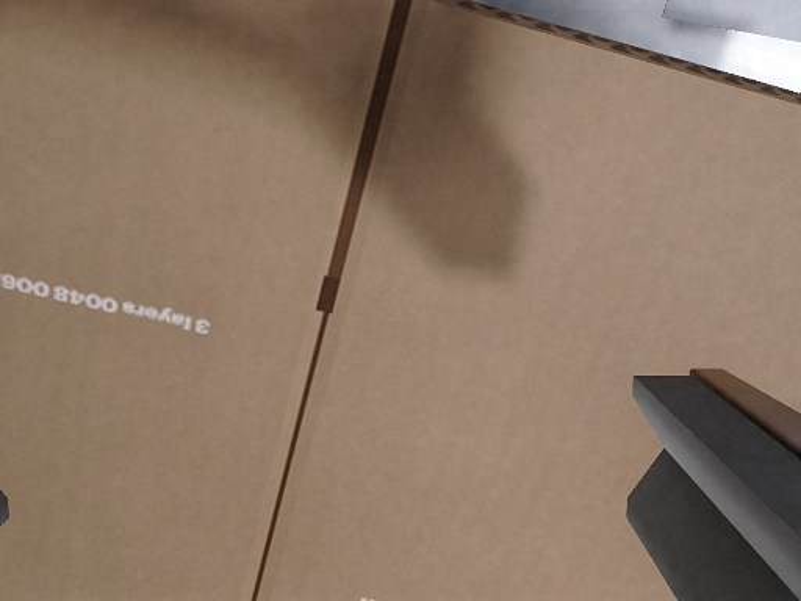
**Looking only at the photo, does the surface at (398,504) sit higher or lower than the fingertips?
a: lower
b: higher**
a

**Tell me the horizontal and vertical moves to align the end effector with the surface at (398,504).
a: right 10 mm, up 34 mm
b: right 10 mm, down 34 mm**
b

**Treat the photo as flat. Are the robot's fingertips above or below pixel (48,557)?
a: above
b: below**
a

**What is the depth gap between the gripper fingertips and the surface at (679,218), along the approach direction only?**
26 mm

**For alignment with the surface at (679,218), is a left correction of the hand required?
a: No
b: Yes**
a

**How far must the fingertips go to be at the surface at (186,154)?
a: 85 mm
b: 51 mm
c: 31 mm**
b

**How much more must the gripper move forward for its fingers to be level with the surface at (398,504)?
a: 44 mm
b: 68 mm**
a

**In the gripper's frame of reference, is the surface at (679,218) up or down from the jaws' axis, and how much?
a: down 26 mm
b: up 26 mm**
b

